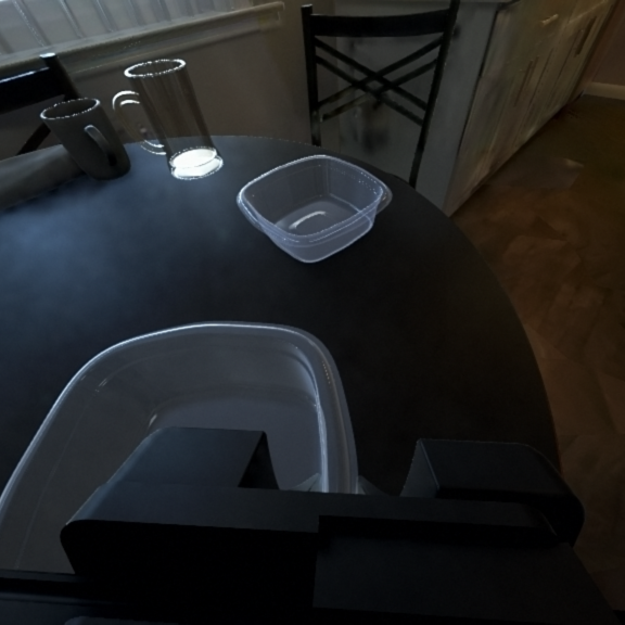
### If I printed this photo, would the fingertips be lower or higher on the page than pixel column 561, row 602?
Higher

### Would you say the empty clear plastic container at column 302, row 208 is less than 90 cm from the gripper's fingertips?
Yes

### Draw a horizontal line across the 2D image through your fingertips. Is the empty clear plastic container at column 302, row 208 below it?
No

